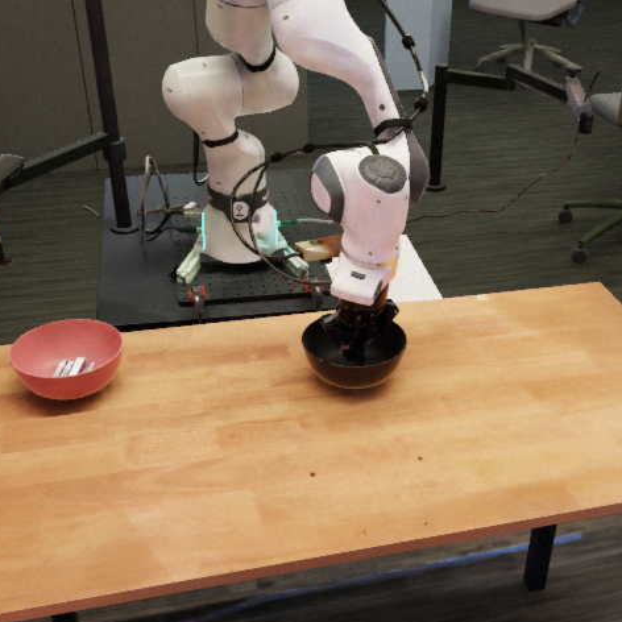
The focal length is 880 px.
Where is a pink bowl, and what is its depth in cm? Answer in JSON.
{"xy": [104, 348], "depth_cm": 144.7}
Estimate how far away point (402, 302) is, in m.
1.717
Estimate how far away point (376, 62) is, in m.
1.298
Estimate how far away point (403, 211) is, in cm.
122.5
